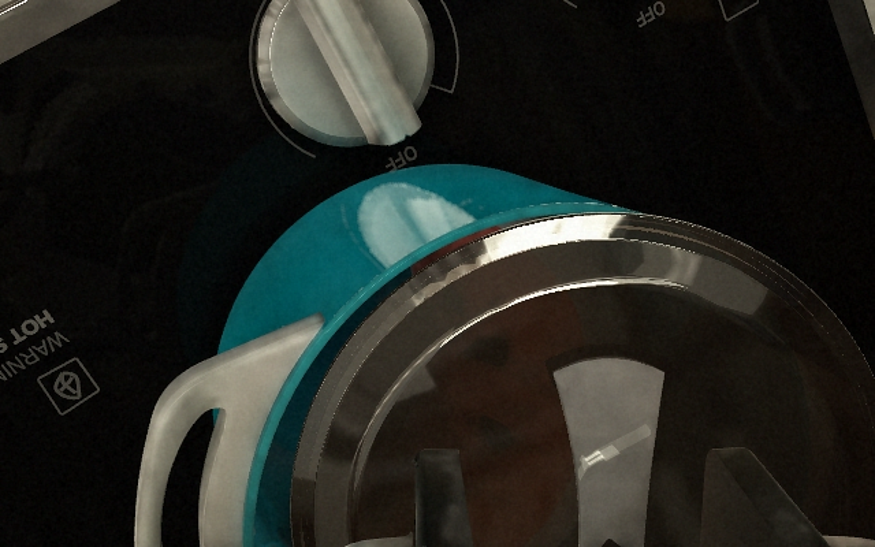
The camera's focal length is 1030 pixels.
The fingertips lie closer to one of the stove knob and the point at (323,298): the point at (323,298).
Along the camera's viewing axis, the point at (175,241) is 238 mm out.
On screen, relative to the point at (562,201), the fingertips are lower.
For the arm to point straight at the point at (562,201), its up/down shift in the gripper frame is 46 mm up.
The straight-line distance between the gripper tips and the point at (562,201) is 51 mm.
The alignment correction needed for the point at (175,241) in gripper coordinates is 82 mm to the left and 28 mm up.
